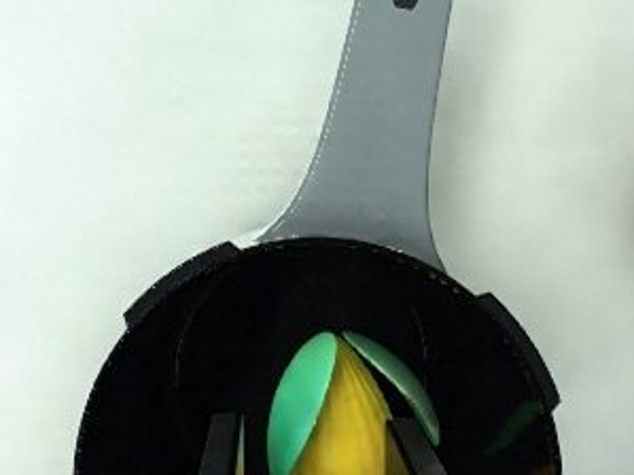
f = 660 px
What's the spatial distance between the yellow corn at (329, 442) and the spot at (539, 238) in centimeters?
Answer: Just about 10.7 centimetres.
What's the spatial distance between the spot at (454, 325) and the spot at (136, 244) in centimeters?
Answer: Just about 11.1 centimetres.
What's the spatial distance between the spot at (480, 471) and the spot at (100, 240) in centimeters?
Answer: Just about 14.2 centimetres.
